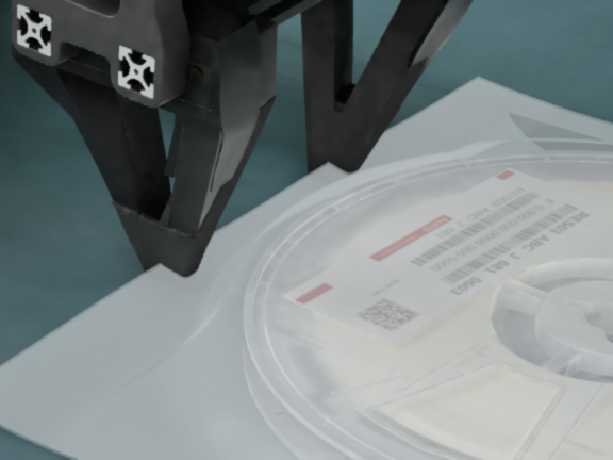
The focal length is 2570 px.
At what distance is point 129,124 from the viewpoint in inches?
24.63

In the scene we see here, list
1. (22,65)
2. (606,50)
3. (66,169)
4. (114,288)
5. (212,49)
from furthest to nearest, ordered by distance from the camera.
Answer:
1. (606,50)
2. (66,169)
3. (114,288)
4. (22,65)
5. (212,49)

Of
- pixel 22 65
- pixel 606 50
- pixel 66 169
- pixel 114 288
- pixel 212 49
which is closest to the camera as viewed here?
pixel 212 49

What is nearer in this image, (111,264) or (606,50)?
(111,264)

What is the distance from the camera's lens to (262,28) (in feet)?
1.937

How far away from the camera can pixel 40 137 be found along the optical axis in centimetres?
72.7

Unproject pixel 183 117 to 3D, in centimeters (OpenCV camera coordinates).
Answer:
(-2.8, -2.6, 59.3)

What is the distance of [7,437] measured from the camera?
0.592m

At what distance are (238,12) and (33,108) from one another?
0.546 feet

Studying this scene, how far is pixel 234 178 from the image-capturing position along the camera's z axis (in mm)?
622

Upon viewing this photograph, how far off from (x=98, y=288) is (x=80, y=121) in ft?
0.173

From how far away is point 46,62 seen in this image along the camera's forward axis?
1.949 ft

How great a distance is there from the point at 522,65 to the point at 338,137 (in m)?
0.100

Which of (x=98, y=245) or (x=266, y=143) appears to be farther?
(x=266, y=143)

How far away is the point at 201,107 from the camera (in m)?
0.584

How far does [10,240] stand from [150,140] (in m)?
0.063

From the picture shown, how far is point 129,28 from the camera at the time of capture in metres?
0.574

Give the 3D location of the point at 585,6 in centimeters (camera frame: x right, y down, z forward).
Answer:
(8.9, -7.1, 81.9)

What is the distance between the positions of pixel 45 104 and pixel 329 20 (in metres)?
0.102

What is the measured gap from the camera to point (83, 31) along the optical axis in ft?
1.913

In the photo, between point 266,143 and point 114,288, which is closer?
point 114,288

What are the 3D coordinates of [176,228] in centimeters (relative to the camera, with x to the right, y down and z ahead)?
(-3.2, 0.0, 63.2)

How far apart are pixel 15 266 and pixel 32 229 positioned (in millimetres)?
20
